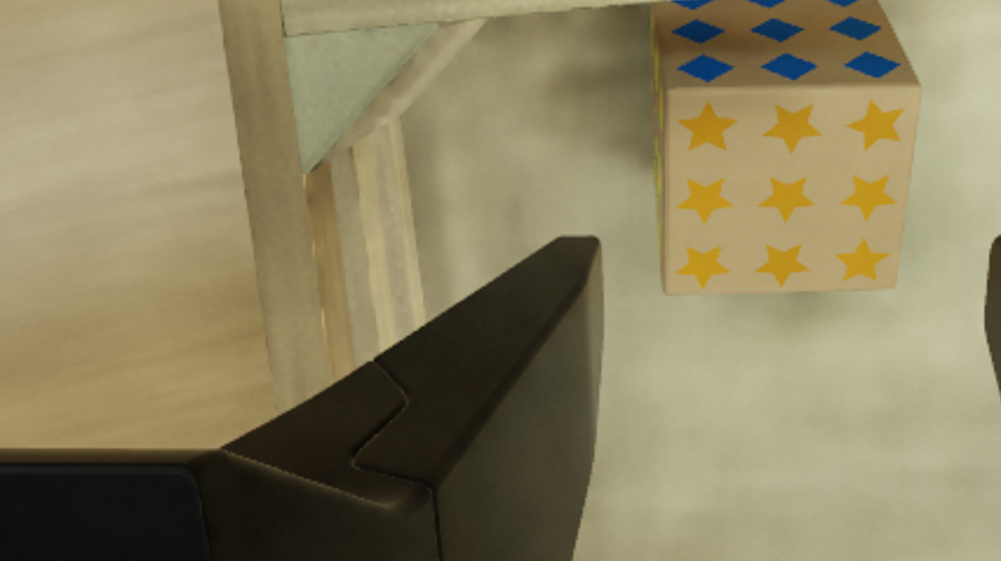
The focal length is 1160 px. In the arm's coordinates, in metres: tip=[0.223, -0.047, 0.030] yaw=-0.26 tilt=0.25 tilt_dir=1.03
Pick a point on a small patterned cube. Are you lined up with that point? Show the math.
Small patterned cube: at (764, 212)
Spot straight below the gripper: (758, 229)
Error right in the image ≈ 0.000 m
Error up in the image ≈ 0.002 m
Image right, in the arm's axes = (cos(yaw), sin(yaw)) = (cos(-0.26), sin(-0.26)) = (0.966, -0.257)
Image up, in the arm's axes = (-sin(yaw), cos(yaw)) = (0.257, 0.966)
Move = error right × image right + error up × image up = 0.000 × (0.966, -0.257) + 0.002 × (0.257, 0.966) = (0.001, 0.002) m
New position = tip + move = (0.223, -0.047) + (0.001, 0.002) = (0.224, -0.045) m
Distance to move = √(0.001² + 0.002²) = 0.002 m
Lined up (within 0.02 m)? 0.002 < 0.02, so yes
